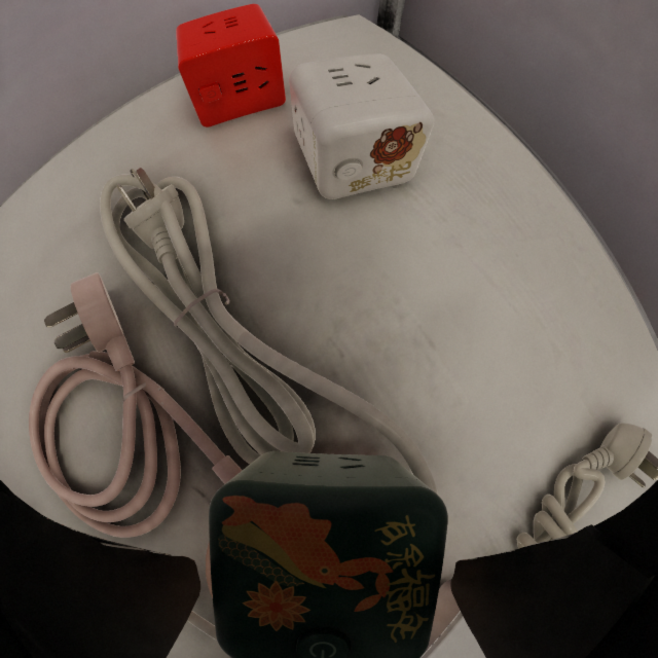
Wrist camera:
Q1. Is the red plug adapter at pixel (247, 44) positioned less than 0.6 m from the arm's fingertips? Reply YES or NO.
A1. YES

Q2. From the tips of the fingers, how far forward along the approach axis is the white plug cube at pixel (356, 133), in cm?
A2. 5

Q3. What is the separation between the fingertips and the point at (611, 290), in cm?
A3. 23

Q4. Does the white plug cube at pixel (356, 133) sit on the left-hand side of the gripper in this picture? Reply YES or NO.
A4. NO

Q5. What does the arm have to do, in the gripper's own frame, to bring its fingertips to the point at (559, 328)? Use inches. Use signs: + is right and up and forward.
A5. [+5, +3, +3]

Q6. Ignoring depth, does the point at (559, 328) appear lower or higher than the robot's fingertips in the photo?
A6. higher

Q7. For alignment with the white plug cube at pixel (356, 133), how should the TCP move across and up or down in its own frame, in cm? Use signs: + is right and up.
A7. [+1, +15]

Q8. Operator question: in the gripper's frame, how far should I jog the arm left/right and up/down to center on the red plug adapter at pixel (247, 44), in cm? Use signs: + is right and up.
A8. [-5, +23]

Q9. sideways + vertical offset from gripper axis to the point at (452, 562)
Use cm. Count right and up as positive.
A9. [+7, -5]

